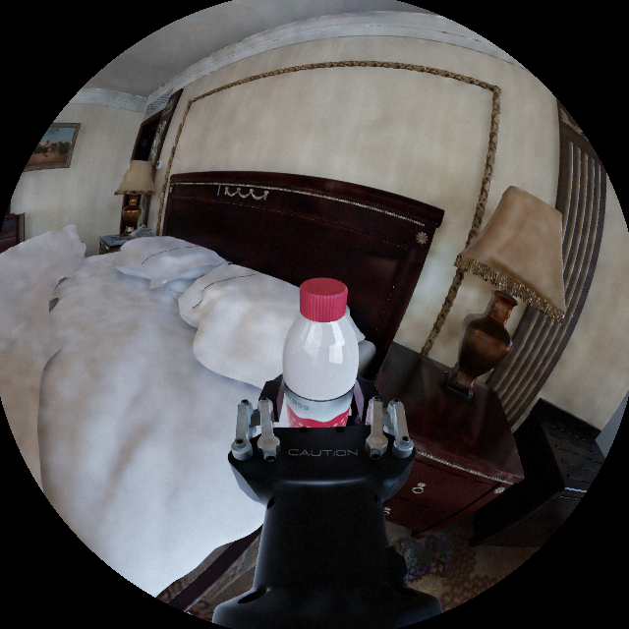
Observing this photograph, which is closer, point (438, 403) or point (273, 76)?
point (438, 403)

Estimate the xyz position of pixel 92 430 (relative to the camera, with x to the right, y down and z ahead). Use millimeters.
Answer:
(-410, 215, 225)

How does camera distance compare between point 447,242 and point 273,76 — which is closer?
point 447,242

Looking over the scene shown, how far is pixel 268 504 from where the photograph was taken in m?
0.066

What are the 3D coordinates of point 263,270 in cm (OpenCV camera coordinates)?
(-26.8, -23.2, 115.2)

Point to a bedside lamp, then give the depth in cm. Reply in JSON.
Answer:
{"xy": [513, 235], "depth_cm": 44.4}

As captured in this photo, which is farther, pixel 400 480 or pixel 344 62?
pixel 344 62

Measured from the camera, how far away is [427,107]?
0.612m

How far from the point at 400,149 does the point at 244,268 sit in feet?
3.113

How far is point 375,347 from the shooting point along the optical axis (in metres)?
0.956

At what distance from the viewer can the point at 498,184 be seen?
1.943 ft

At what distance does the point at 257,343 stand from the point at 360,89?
127.7 centimetres

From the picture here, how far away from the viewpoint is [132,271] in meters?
0.828

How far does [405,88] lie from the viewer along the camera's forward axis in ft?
2.010

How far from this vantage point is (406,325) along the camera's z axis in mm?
942

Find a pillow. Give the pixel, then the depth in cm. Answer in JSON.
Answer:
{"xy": [160, 267], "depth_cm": 91.1}

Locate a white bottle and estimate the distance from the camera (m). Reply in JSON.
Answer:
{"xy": [328, 399], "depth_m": 0.161}

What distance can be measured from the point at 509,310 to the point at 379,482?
0.776 metres

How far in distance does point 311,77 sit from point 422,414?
1.700 metres

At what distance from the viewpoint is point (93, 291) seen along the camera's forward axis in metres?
0.651
